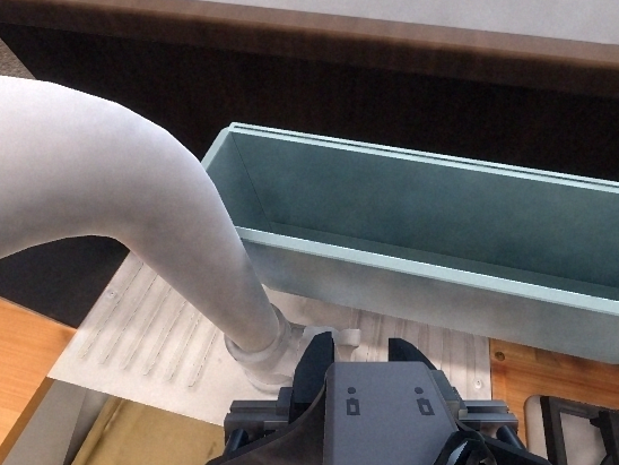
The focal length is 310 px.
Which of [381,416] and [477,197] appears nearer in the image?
[381,416]

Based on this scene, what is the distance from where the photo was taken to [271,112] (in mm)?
315

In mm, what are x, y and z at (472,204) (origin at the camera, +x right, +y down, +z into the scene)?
(75, -13, 136)

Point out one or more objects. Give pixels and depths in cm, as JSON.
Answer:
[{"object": "tap spout", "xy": [124, 181], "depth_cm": 5.5}]

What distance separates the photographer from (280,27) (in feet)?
0.736

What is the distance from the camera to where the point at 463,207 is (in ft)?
0.457

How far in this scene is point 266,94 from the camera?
0.297m

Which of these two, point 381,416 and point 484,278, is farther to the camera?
point 484,278

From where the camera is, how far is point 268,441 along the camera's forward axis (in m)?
0.094

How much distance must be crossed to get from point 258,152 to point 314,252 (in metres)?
0.065

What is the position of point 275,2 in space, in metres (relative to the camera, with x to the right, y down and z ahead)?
(-0.010, -0.069, 0.091)

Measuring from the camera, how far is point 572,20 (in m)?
0.072

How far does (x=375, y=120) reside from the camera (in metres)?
0.286

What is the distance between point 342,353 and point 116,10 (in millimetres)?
303

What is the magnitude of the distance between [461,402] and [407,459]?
0.217 ft

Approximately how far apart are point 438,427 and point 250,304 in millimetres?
81

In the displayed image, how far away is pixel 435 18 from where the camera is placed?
0.081m

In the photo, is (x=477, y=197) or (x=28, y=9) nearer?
(x=477, y=197)
